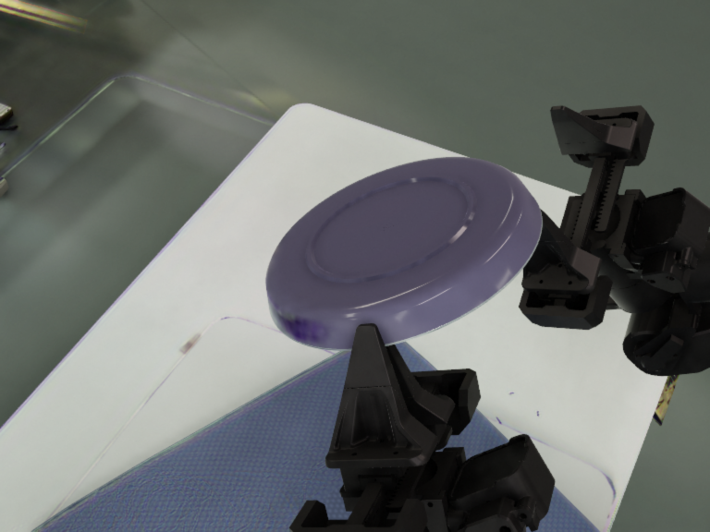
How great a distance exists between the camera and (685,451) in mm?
1964

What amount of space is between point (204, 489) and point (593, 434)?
16.01 inches

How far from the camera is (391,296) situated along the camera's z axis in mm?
546

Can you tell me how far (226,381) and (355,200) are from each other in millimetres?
469

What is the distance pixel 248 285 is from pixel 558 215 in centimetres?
40.6

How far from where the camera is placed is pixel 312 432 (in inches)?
37.94

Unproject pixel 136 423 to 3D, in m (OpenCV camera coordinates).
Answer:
(-0.227, 0.164, 1.029)

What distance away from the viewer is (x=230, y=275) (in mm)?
1174

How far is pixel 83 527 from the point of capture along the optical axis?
2.928ft

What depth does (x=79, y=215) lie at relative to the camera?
7.787 ft

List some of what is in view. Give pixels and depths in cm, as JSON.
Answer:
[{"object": "plate", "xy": [422, 258], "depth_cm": 56.3}]

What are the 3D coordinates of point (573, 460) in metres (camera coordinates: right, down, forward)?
(0.224, 0.199, 1.012)

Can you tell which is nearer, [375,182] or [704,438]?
[375,182]

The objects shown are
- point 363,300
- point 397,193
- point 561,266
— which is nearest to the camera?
point 363,300

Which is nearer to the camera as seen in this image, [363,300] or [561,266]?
[363,300]

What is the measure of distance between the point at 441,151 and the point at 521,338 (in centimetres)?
33.2

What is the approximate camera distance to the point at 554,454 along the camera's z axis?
1.016 metres

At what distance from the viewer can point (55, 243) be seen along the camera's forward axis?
2.309 metres
